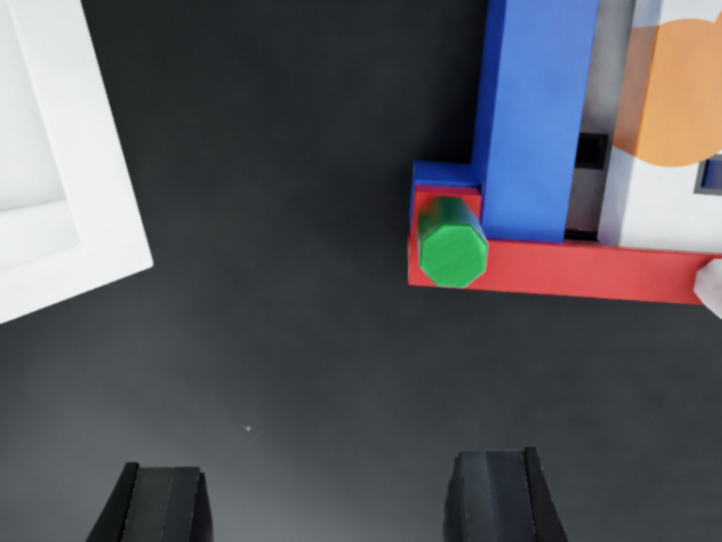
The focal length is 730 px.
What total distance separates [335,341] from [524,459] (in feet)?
0.42

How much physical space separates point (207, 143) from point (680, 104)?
132 millimetres

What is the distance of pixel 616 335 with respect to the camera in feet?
0.76

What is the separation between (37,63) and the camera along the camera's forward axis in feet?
0.51

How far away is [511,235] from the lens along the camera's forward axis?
183mm

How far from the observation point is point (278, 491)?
256 mm

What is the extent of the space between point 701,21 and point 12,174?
0.20 m

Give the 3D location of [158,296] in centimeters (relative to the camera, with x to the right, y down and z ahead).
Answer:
(-6.6, 0.8, 23.6)

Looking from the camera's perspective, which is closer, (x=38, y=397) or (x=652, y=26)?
(x=652, y=26)

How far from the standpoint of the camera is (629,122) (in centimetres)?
18.1

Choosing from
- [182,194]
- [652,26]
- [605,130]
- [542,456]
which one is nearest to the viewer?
[652,26]

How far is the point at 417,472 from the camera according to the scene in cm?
25.0

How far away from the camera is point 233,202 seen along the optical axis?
0.23 metres

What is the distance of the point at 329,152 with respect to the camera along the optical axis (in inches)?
8.64

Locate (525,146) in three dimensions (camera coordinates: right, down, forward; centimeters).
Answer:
(4.0, -3.0, 17.6)

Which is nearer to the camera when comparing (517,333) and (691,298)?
(691,298)
